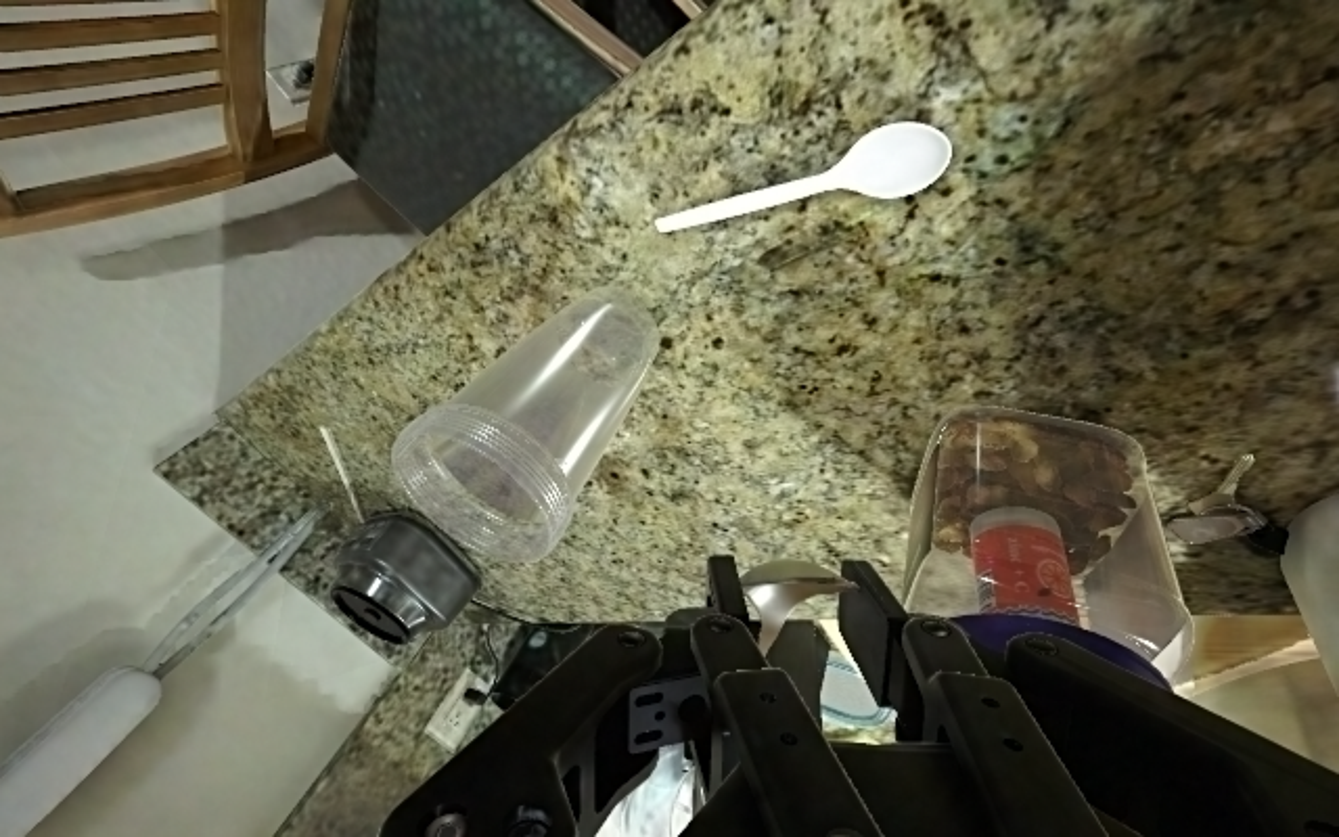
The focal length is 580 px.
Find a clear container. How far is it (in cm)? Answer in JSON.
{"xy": [545, 390], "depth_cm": 31.8}
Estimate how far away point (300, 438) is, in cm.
77.7
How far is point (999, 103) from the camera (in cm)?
27.0
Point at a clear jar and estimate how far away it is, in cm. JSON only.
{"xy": [973, 517], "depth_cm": 29.9}
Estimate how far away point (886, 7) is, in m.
0.26
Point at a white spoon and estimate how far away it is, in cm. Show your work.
Location: (890, 162)
Edge pixels: (712, 221), (949, 142)
Size in pixels = sqrt((949 - 712)^2 + (221 - 142)^2) = 250 px
True size ≈ 13.1 cm
Depth = focal length * true size / size in pixels = 580 * 13.1 / 250 = 30.4 cm
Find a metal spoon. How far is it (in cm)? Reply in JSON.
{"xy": [793, 580], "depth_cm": 13.0}
